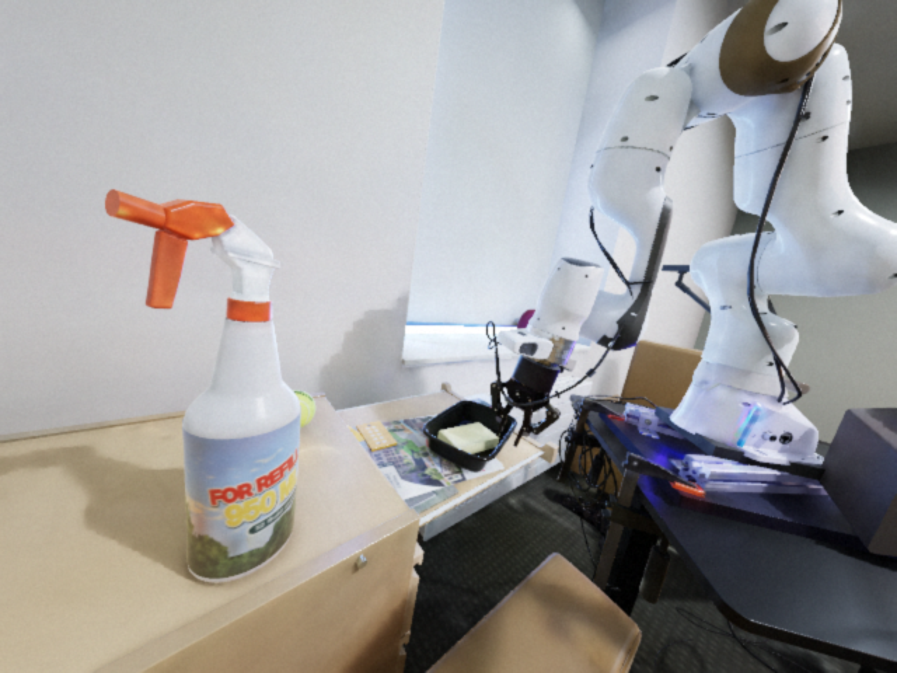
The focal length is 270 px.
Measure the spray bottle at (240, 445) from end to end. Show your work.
Real span ~ 22.6 cm
Endpoints: (234, 580), (246, 322)
Apparent span = sqrt((246 - 234)**2 + (580 - 322)**2) = 258 px
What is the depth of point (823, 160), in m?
0.377
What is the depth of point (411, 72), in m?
0.651
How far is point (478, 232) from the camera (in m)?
1.374
